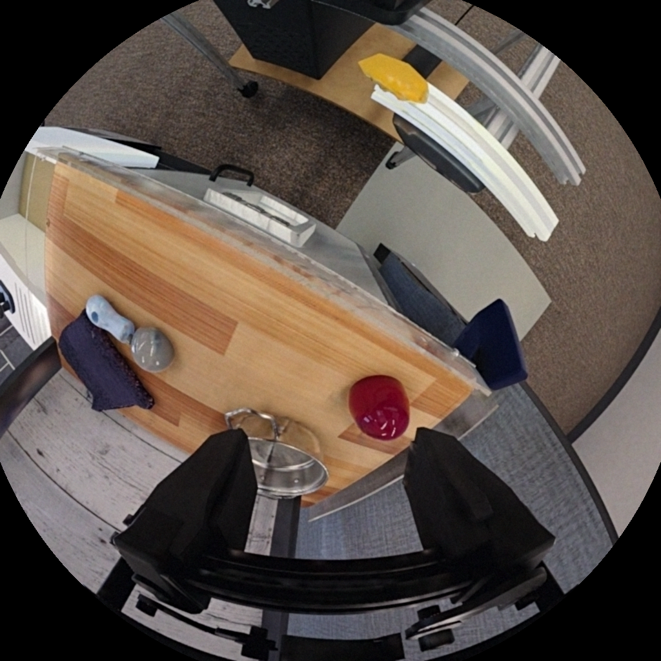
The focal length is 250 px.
1. Which is farther out, the blue handled utensil at [153, 345] or the metal pot at [277, 444]?
the metal pot
2. Say the depth of the purple towel at [93, 365]. Answer in centimeters.
~14.9cm
3. What's the distance to the spot at [182, 266] from the camera position? Answer in centimeters.
~12.1cm
4. Which one is closer to the lens, the spot at [242, 208] or the spot at [336, 490], in this image?
the spot at [242, 208]
